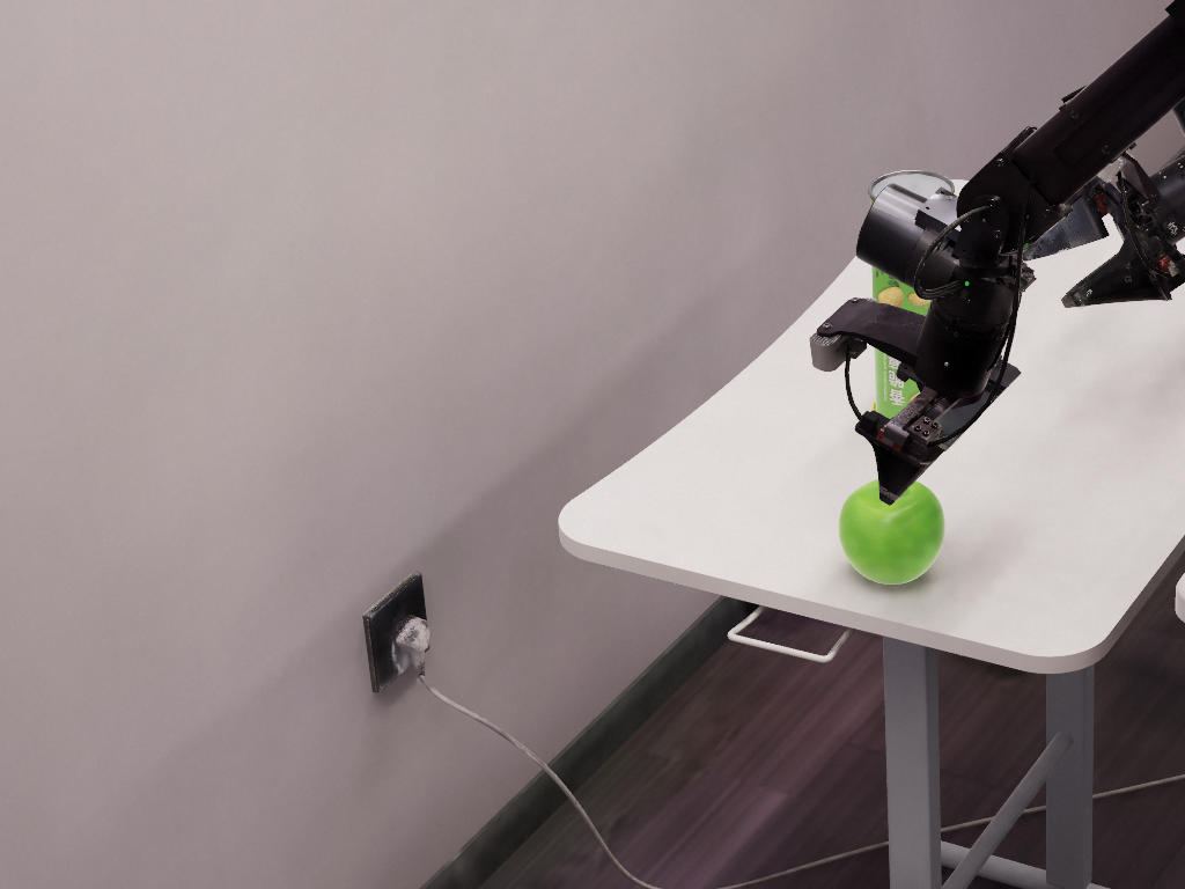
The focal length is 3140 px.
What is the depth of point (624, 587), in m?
3.310
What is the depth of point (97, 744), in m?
2.593
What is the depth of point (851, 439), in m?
2.581
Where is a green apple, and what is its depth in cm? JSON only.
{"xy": [912, 542], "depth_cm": 234.5}
